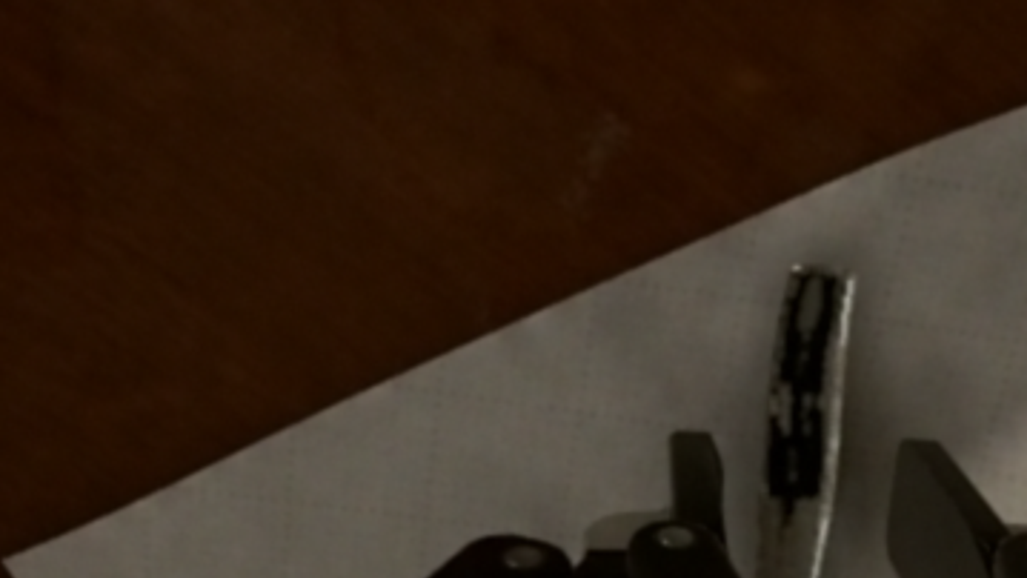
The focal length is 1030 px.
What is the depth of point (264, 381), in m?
0.19
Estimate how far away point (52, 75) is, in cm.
17.1
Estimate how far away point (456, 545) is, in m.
0.20
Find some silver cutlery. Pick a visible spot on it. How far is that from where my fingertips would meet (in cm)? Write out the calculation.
Where the fingertips would meet: at (797, 486), depth ≈ 17.5 cm
Silver cutlery: at (811, 467), depth ≈ 18.8 cm
Ahead = object depth - fingertip depth = 18.8 - 17.5 = 1.3 cm
Right of the fingertips ≈ 0.4 cm
Down from the fingertips ≈ -0.2 cm
Total distance = √(ahead² + right² + down²) = √(1.3² + 0.4² + (-0.2)²) = 1.4 cm
